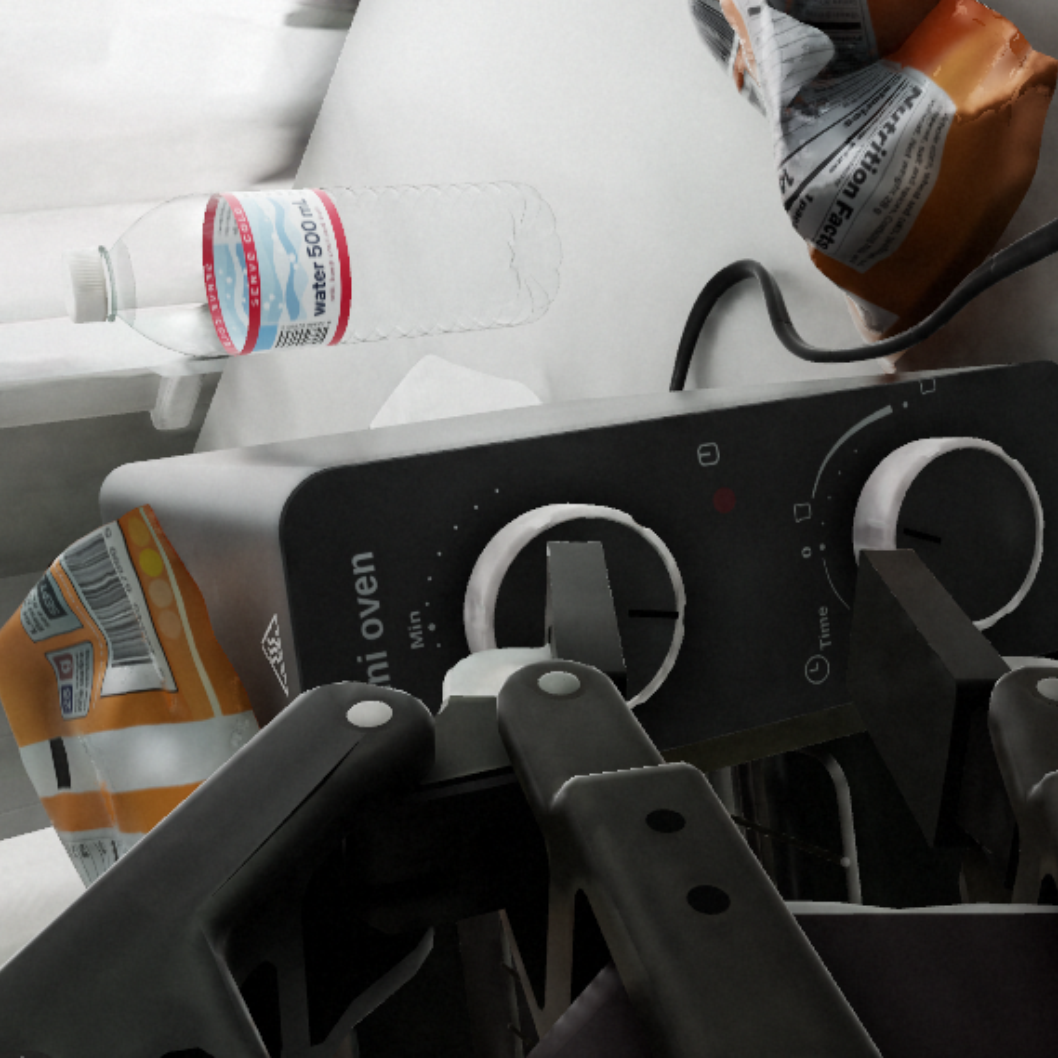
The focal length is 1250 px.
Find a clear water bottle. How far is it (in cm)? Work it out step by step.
Location: (343, 270)
Edge pixels: (106, 280), (563, 257)
Span in pixels = sqrt((563 - 106)**2 + (280 - 257)**2) = 458 px
Physical span ~ 18.0 cm
Distance from the camera = focal length * physical span / span in pixels = 1250 * 18.0 / 458 = 49.1 cm
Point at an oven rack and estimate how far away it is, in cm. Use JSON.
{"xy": [854, 884], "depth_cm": 28.9}
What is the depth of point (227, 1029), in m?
0.079
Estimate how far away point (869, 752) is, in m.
0.371
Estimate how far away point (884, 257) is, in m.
0.307
